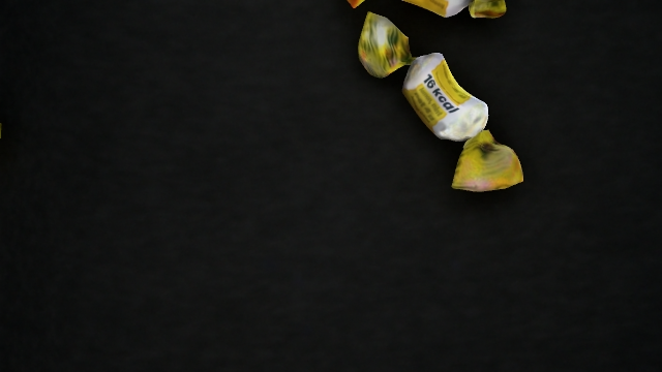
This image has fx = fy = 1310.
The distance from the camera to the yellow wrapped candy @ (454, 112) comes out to 0.34 m.
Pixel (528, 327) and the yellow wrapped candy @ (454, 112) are 0.06 m apart.
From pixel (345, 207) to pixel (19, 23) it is 0.10 m.
